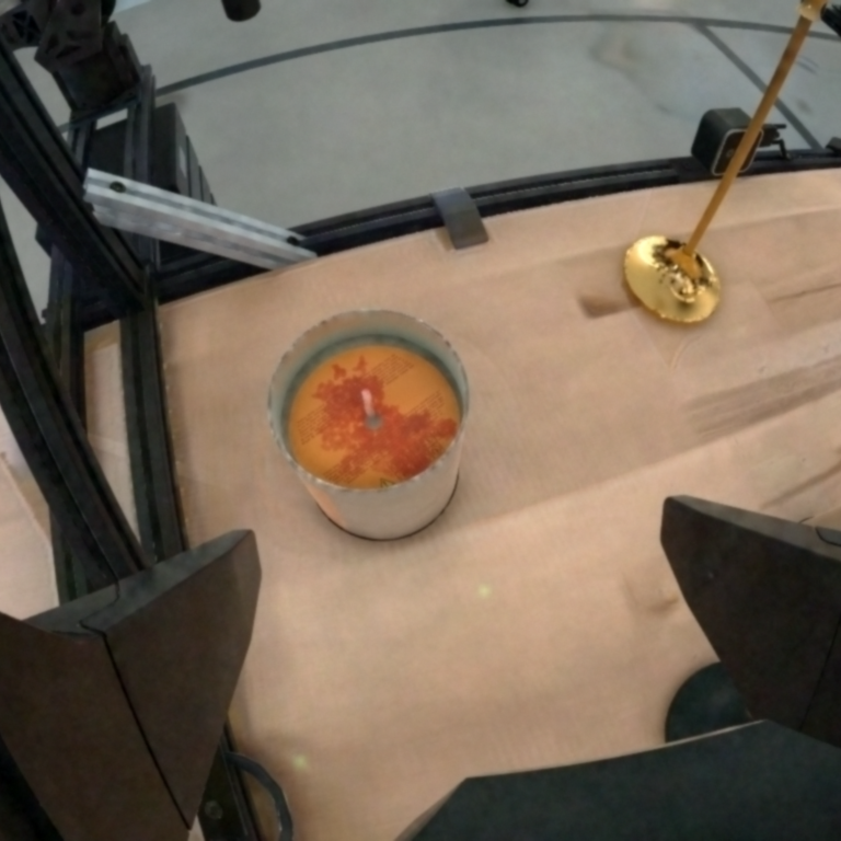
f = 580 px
For my lab report, what is the width of the orange candle at (354, 508)?
Answer:
Measured across, the orange candle at (354, 508) comes to 7.6 centimetres.
The orange candle at (354, 508) — depth?
Answer:
The picture puts the orange candle at (354, 508) at a depth of 22.3 centimetres.
